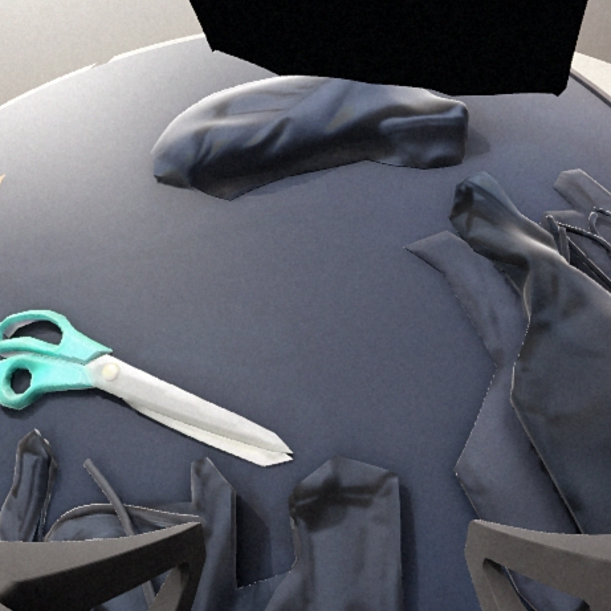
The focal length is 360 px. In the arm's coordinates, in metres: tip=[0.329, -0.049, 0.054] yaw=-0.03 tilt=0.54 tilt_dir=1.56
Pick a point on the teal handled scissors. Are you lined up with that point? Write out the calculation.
Teal handled scissors: pixel (252, 447)
Where the gripper would land: (335, 538)
Gap right in the picture ≈ -0.039 m
Gap up in the picture ≈ 0.043 m
Picture right, in the arm's axes = (cos(yaw), sin(yaw)) = (cos(-0.03), sin(-0.03)) = (1.000, -0.030)
Picture up, in the arm's axes = (-sin(yaw), cos(yaw)) = (0.030, 1.000)
Move = gap right × picture right + gap up × picture up = -0.039 × (1.000, -0.030) + 0.043 × (0.030, 1.000) = (-0.038, 0.044) m
Target = tip + move = (0.329, -0.049) + (-0.038, 0.044) = (0.291, -0.005) m
Length of the move = √((-0.038)² + 0.044²) = 0.058 m
Lined up (within 0.02 m)? 0.058 ≥ 0.02, so no
